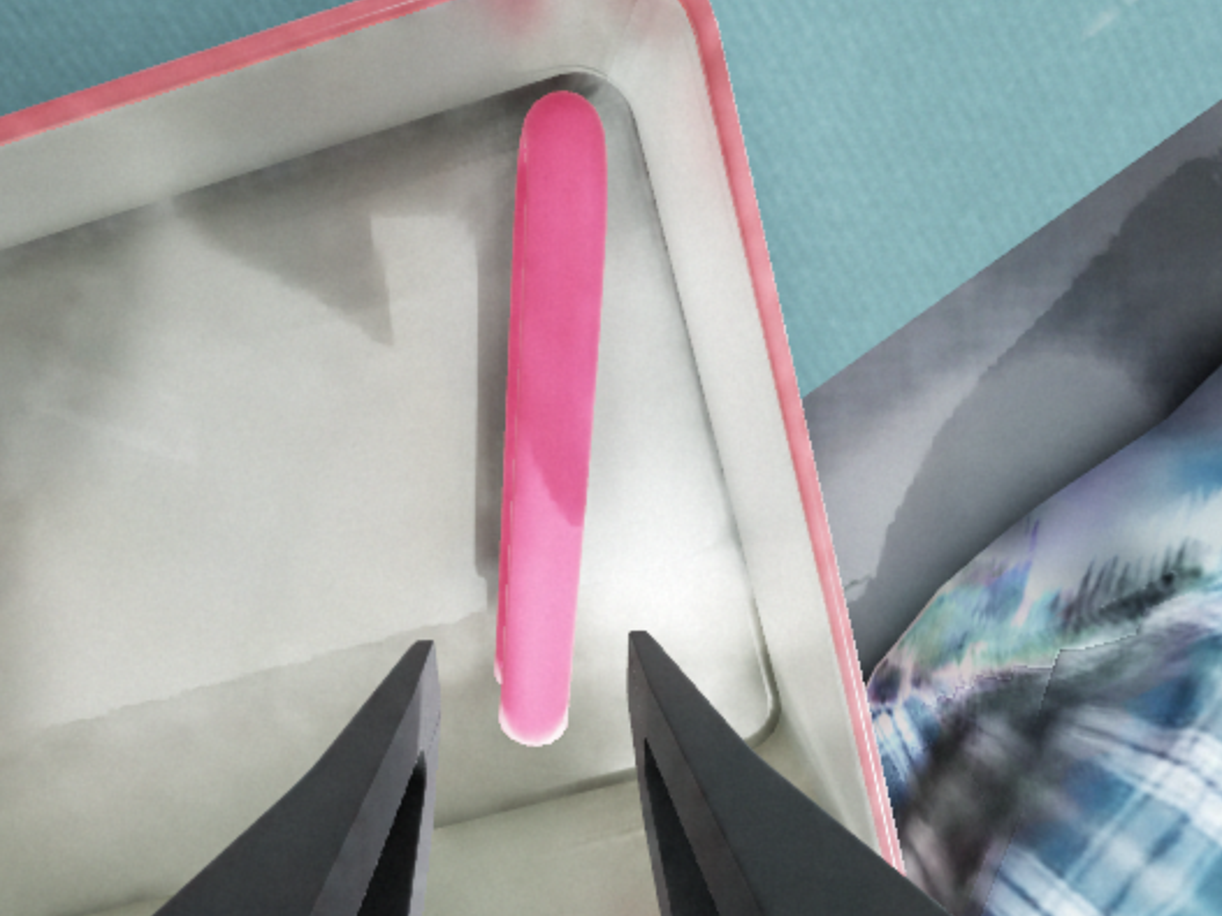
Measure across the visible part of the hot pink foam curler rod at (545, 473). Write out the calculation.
Physical size ≈ 12.5 cm
Endpoints: (529, 743), (568, 92)
Size in pixels = √((568 - 529)² + (743 - 92)²) = 652 px
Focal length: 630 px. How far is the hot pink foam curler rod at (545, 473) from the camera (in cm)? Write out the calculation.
Depth = focal length × physical size / size in pixels = 630 × 12.5 / 652 = 12.1 cm
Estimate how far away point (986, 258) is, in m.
0.142
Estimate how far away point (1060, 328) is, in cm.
14.8
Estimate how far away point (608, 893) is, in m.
0.139
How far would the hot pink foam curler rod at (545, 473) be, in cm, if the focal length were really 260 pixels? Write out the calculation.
Depth = focal length × physical size / size in pixels = 260 × 12.5 / 652 = 5.0 cm
